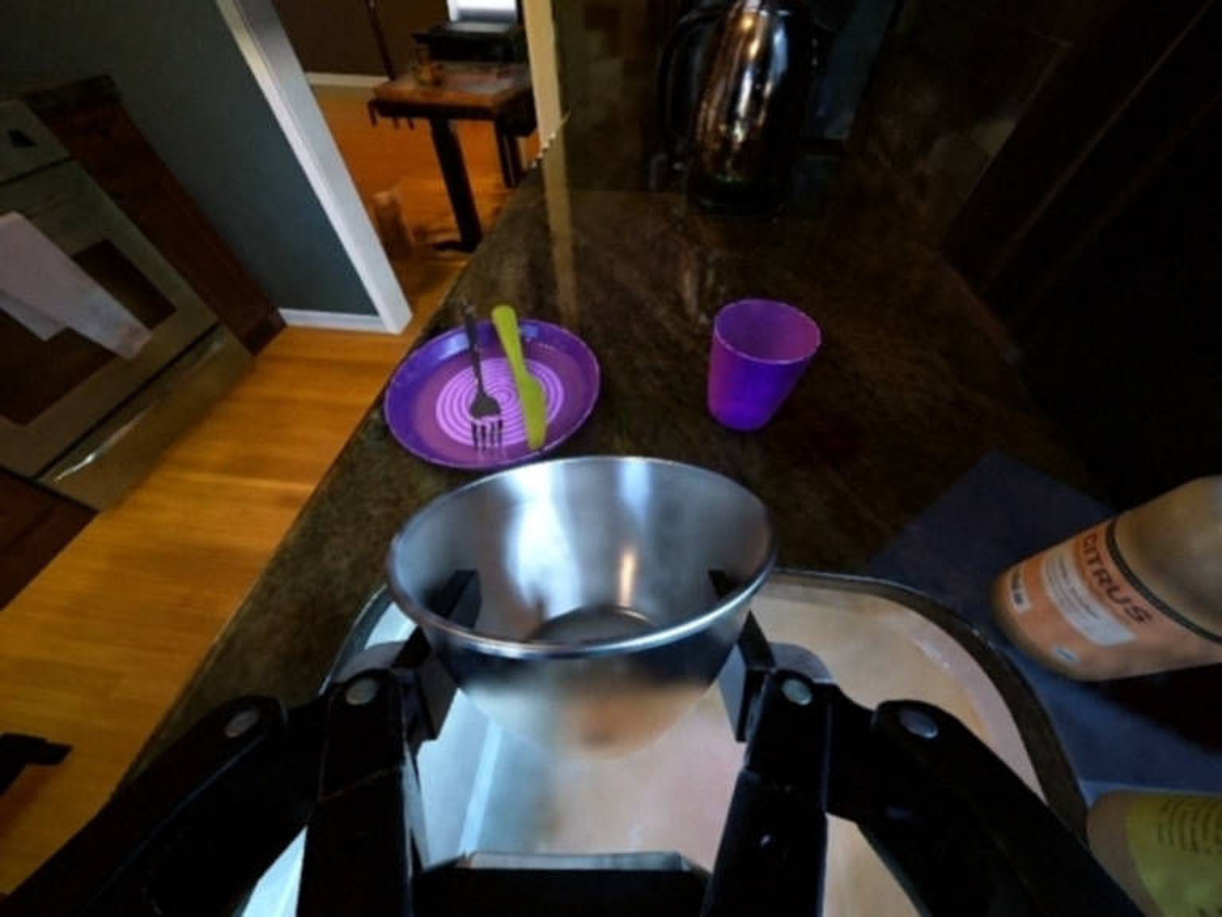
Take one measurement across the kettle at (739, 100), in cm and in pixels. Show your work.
True span ≈ 21.0 cm
Edge pixels: (657, 74), (805, 122)
Apparent span = √((805 − 657)² + (122 − 74)²) = 156 px
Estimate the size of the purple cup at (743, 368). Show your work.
True span ≈ 10.2 cm
Edge pixels: (714, 416), (784, 304)
Apparent span = √((784 − 714)² + (416 − 304)²) = 132 px
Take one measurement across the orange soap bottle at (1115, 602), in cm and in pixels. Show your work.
True span ≈ 7.9 cm
Edge pixels: (1103, 522), (1127, 676)
Apparent span = √((1127 − 1103)² + (676 − 522)²) = 156 px
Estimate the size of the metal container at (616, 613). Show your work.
True span ≈ 8.8 cm
Edge pixels: (466, 697), (696, 466)
Apparent span = √((696 − 466)² + (697 − 466)²) = 326 px
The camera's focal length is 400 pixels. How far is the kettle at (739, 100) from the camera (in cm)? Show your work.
Distance from the camera = focal length × true span ÷ apparent span = 400 × 21.0 ÷ 156 = 53.8 cm
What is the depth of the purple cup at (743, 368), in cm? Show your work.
Distance from the camera = focal length × true span ÷ apparent span = 400 × 10.2 ÷ 132 = 30.9 cm
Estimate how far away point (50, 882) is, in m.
0.05
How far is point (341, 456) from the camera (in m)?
0.34
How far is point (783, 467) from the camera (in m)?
0.33
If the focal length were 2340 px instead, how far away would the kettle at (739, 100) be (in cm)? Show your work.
Distance from the camera = focal length × true span ÷ apparent span = 2340 × 21.0 ÷ 156 = 315.0 cm
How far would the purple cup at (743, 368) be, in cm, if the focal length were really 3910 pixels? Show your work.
Distance from the camera = focal length × true span ÷ apparent span = 3910 × 10.2 ÷ 132 = 302.1 cm
